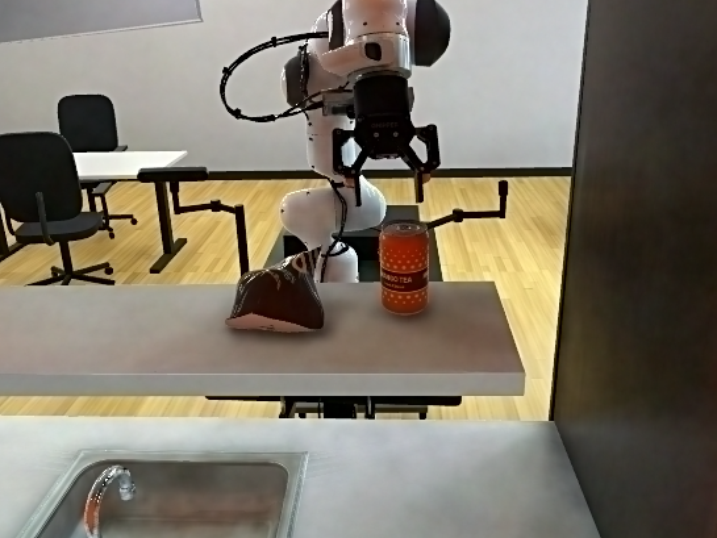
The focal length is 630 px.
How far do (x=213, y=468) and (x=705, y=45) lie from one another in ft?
3.692

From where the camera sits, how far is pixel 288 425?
140.3 cm

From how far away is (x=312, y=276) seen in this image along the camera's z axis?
77.4 cm

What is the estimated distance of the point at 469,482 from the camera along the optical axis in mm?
1230

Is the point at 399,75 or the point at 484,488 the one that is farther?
the point at 484,488

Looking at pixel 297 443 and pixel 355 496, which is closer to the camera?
pixel 355 496

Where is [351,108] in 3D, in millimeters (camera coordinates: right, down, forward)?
(-10, -232, 898)

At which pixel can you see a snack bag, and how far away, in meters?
(275, 292), 0.728 meters

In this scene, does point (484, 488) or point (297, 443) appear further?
point (297, 443)

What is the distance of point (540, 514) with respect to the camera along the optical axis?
3.773 ft

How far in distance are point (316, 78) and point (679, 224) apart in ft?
2.472

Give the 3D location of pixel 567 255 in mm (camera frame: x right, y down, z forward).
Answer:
(415, -27, 1255)

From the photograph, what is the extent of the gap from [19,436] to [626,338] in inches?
48.99

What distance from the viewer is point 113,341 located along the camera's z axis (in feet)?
2.366

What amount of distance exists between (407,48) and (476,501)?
818 millimetres

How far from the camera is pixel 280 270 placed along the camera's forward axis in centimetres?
74.9

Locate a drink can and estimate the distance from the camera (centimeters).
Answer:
(401,293), 73.4 centimeters

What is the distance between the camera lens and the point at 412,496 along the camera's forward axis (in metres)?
1.198

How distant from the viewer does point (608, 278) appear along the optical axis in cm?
102.3
